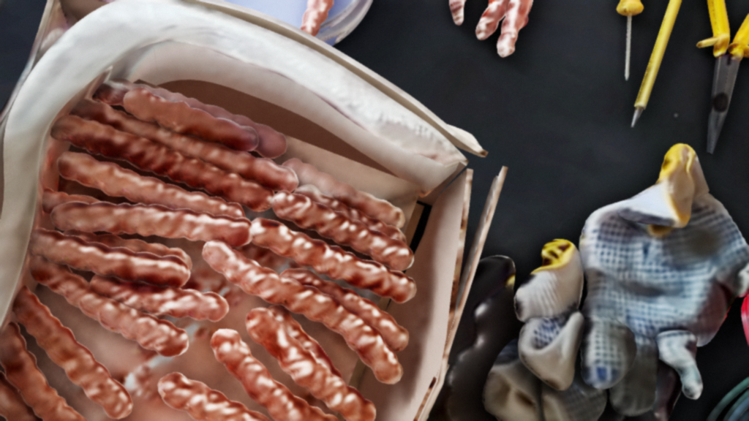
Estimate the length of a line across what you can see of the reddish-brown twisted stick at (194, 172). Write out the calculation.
Physical size: about 13.3 cm
Edges: (54, 123), (271, 199)
Size in the image = sqrt((271 - 54)^2 + (199 - 123)^2) = 230 px
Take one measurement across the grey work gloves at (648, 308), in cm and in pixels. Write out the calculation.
Physical size: about 13.6 cm
Edges: (542, 258), (712, 338)
Size in the image = sqrt((712 - 542)^2 + (338 - 258)^2) = 188 px
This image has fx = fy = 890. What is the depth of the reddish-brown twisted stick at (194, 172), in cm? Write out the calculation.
Distance = focal length * physical size / size in the image = 890 * 13.3 / 230 = 51.5 cm
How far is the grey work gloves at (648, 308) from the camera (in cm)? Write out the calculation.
Distance = focal length * physical size / size in the image = 890 * 13.6 / 188 = 64.4 cm
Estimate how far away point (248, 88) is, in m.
0.575
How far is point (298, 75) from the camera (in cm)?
49.2
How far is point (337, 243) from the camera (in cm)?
54.8
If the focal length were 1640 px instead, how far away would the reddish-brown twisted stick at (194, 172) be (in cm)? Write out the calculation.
Distance = focal length * physical size / size in the image = 1640 * 13.3 / 230 = 94.8 cm
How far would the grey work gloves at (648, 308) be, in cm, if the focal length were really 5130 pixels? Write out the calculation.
Distance = focal length * physical size / size in the image = 5130 * 13.6 / 188 = 371.1 cm
